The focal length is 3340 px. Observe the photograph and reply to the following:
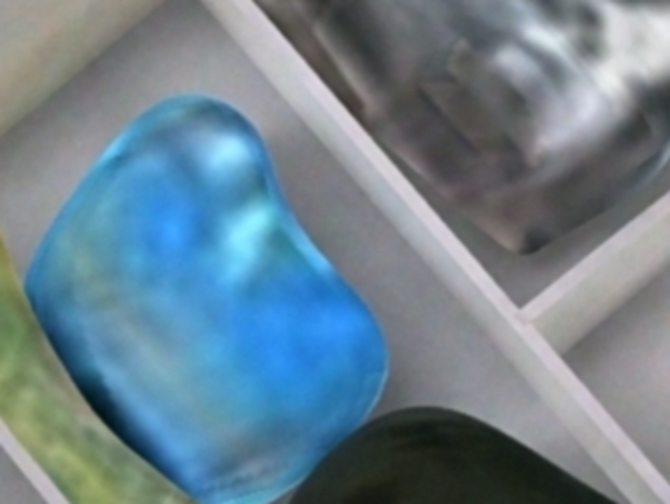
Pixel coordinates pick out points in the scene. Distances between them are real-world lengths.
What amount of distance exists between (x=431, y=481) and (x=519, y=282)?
53mm

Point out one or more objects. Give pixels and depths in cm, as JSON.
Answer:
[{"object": "shiny dark packet", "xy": [571, 16], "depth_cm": 34.6}]

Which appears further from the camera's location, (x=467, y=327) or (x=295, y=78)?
(x=467, y=327)

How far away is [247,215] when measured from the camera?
327 mm

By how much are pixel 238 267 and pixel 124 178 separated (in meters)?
0.01

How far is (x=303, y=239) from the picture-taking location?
0.33 metres

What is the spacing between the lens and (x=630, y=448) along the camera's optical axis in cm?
31.6

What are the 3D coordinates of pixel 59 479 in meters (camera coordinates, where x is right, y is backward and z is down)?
(-0.026, -0.317, 0.022)

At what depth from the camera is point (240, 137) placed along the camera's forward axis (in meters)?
0.33

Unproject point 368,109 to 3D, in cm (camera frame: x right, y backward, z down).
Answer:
(0.3, -34.6, -1.5)

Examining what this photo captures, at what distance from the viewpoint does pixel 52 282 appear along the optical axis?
1.080 ft

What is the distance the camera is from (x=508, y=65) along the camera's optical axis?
0.34m

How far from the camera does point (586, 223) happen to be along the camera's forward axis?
1.162ft

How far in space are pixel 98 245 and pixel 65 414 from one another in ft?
0.06

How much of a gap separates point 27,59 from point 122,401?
4.2 centimetres

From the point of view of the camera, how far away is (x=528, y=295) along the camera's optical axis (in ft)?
1.16
